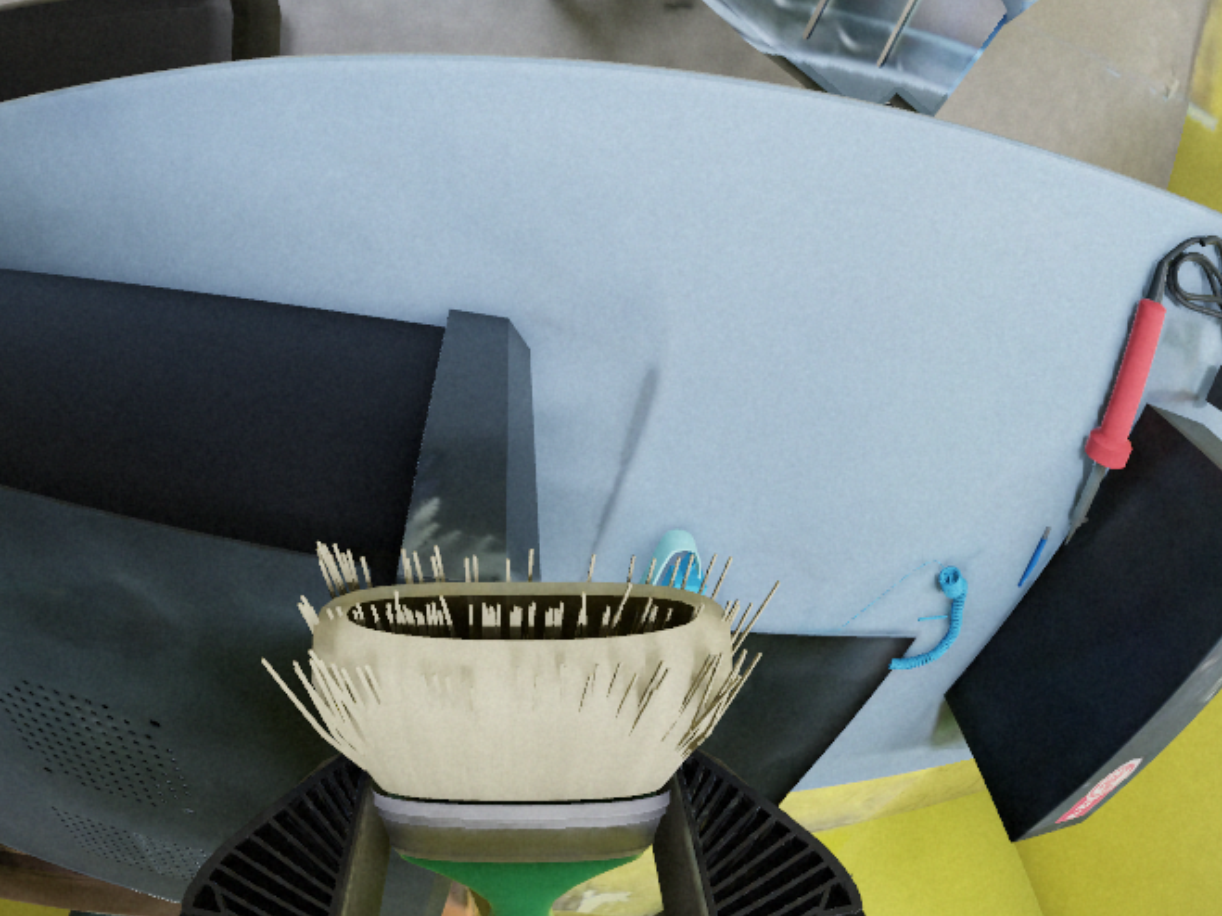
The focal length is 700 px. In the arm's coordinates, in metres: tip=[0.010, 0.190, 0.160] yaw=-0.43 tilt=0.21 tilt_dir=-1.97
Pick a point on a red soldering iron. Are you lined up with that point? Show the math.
Red soldering iron: pixel (1137, 355)
Going straight down, the gripper lands at: (516, 316)
Offset right in the image ≈ 0.375 m
Offset up in the image ≈ -0.005 m
Image right, in the arm's axes = (cos(yaw), sin(yaw)) = (cos(-0.43), sin(-0.43)) = (0.909, -0.417)
Image up, in the arm's axes = (-sin(yaw), cos(yaw)) = (0.417, 0.909)
Move = offset right × image right + offset up × image up = 0.375 × (0.909, -0.417) + (-0.005) × (0.417, 0.909) = (0.339, -0.161) m
Goal = tip + move = (0.010, 0.190) + (0.339, -0.161) = (0.349, 0.029) m
Length of the move = √(0.339² + (-0.161)²) = 0.375 m
Lined up (within 0.02 m)? 0.375 ≥ 0.02, so no
